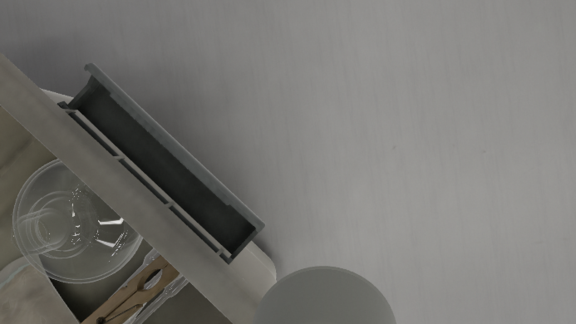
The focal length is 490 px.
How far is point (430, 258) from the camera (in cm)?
33.7
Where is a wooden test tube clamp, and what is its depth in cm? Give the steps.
Position in the image: (126, 306)
Edges: (121, 287), (139, 308)
Apparent span = √((139 − 121)² + (308 − 287)²) = 28 px
Real span ≈ 1.8 cm
Depth = focal length × real span ÷ apparent span = 490 × 1.8 ÷ 28 = 31.5 cm
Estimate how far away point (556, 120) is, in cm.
33.1
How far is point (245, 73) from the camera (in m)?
0.340
